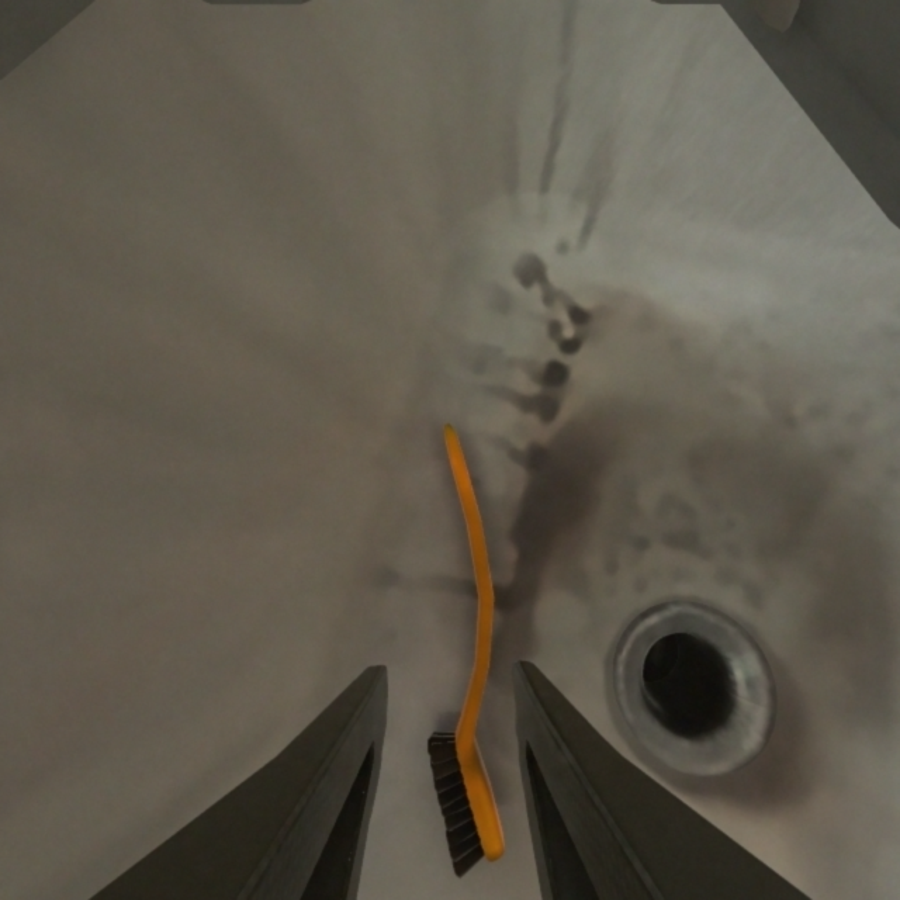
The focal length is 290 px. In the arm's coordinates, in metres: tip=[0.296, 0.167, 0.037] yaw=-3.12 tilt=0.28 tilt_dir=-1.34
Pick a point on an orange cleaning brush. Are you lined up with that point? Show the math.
Orange cleaning brush: pixel (466, 786)
Spot straight below the gripper: (456, 617)
Offset right in the image ~ 0.003 m
Offset up in the image ~ -0.049 m
Image right, in the arm's axes = (cos(yaw), sin(yaw)) = (cos(-3.12), sin(-3.12)) = (-1.000, -0.022)
Image up, in the arm's axes = (-sin(yaw), cos(yaw)) = (0.022, -1.000)
Move = offset right * image right + offset up * image up = 0.003 * (-1.000, -0.022) + (-0.049) * (0.022, -1.000) = (-0.004, 0.049) m
Goal = tip + move = (0.296, 0.167) + (-0.004, 0.049) = (0.292, 0.216) m
Length of the move = sqrt((-0.004)**2 + 0.049**2) = 0.049 m
Lined up (within 0.02 m)? 0.049 >= 0.02, so no
